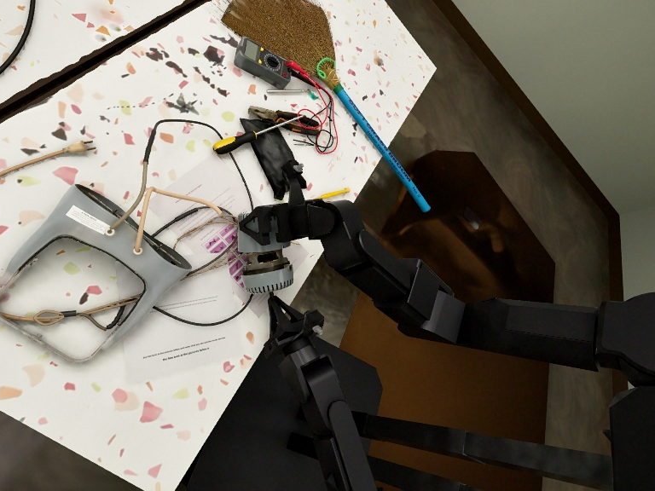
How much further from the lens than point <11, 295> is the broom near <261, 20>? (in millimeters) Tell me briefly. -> 397 millimeters, approximately.
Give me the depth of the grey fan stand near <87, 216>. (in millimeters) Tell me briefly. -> Somewhere near 557 millimeters.
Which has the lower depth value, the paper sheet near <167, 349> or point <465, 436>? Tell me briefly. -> The paper sheet near <167, 349> is the nearer one.
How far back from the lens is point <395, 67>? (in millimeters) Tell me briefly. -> Close to 1251 millimeters.
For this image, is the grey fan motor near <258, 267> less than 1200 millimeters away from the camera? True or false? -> True
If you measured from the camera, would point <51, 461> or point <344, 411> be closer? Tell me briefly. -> Closer: point <344, 411>
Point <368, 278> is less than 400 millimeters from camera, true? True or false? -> False
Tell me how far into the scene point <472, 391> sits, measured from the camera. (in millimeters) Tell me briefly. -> Point <472, 391> sits about 2163 millimeters away.
